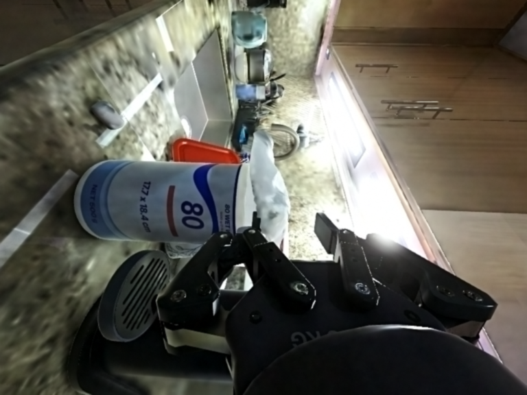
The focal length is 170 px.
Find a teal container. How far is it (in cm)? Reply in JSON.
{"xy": [250, 31], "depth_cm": 84.4}
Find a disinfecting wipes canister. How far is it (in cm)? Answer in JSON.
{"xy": [101, 197], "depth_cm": 18.5}
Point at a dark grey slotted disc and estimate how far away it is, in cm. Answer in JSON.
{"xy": [125, 291], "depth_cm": 16.5}
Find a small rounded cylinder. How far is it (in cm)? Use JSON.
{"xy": [104, 111], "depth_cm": 20.6}
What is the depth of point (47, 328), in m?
0.171
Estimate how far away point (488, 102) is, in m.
0.726
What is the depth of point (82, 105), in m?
0.194
